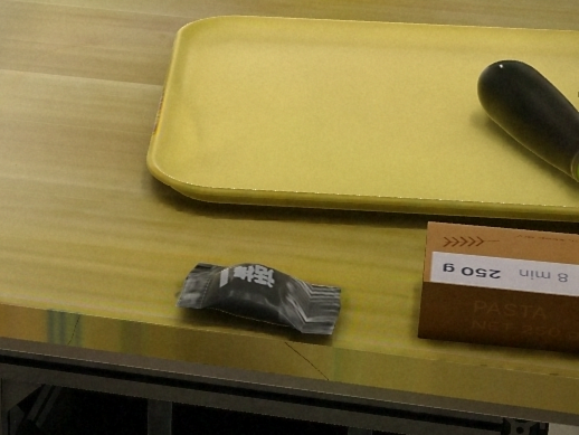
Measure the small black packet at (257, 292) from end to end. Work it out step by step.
True size ≈ 8.9 cm
Endpoints: (185, 278), (339, 310)
Apparent size = sqrt((339 - 185)^2 + (310 - 278)^2) = 157 px
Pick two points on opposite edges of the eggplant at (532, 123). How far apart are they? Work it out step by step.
True size ≈ 4.3 cm
Endpoints: (517, 141), (560, 91)
Apparent size = sqrt((560 - 517)^2 + (141 - 91)^2) = 66 px
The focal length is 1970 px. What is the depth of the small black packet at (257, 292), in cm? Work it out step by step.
Depth = focal length * true size / apparent size = 1970 * 8.9 / 157 = 111.7 cm
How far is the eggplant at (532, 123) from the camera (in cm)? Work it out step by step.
Depth = focal length * true size / apparent size = 1970 * 4.3 / 66 = 128.3 cm
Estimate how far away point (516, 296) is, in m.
1.049
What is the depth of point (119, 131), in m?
1.320
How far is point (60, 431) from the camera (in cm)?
188.2
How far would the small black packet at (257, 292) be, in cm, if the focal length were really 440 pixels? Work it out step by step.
Depth = focal length * true size / apparent size = 440 * 8.9 / 157 = 24.9 cm
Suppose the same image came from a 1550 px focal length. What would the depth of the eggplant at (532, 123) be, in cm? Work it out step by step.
Depth = focal length * true size / apparent size = 1550 * 4.3 / 66 = 101.0 cm
